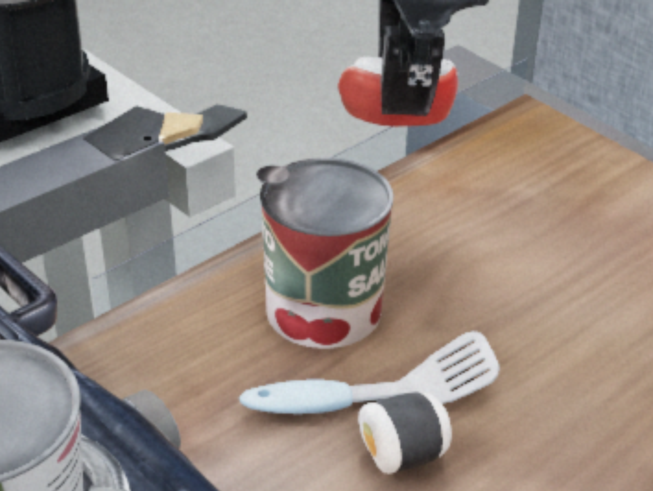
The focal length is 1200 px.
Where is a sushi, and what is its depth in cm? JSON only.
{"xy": [406, 429], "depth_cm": 51.5}
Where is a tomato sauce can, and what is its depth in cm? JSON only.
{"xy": [342, 283], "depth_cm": 57.0}
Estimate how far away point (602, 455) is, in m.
0.553
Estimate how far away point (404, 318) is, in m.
0.619
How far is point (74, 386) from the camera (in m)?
0.418
